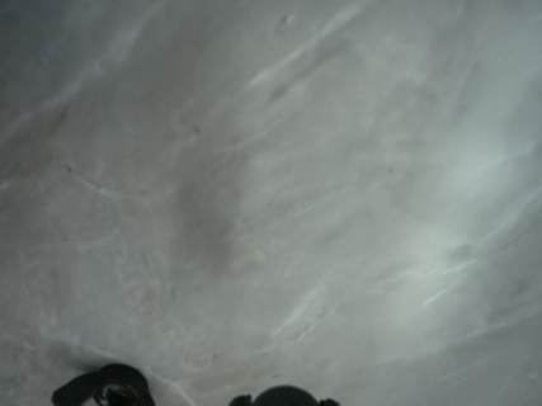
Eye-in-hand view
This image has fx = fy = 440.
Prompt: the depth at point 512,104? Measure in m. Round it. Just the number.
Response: 0.12

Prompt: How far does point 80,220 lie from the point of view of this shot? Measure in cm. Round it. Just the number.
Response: 15

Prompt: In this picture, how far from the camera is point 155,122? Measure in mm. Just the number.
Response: 133

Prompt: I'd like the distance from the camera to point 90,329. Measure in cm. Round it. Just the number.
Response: 17

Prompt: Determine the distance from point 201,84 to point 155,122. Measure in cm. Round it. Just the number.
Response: 2

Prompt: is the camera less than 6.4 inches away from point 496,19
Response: Yep.

